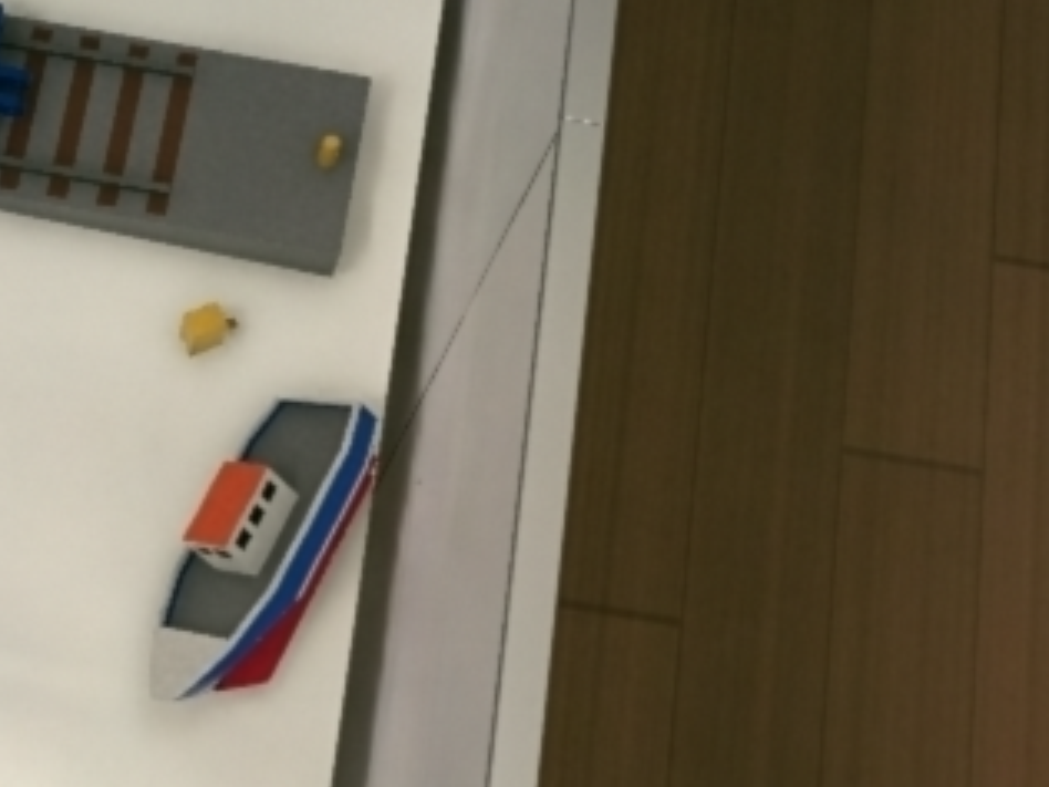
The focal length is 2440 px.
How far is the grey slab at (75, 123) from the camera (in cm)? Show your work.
Real span ≈ 13.9 cm
Edges: (56, 222), (94, 30)
Span in pixels = √((94 - 56)² + (222 - 30)²) = 196 px
Depth = focal length · real span / span in pixels = 2440 · 13.9 / 196 = 173.0 cm
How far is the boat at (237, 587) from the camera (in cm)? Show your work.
Real span ≈ 22.6 cm
Edges: (181, 700), (332, 399)
Span in pixels = √((332 - 181)² + (700 - 399)²) = 337 px
Depth = focal length · real span / span in pixels = 2440 · 22.6 / 337 = 163.6 cm
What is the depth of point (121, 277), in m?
1.667
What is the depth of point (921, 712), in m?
2.423
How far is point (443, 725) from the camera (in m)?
1.321
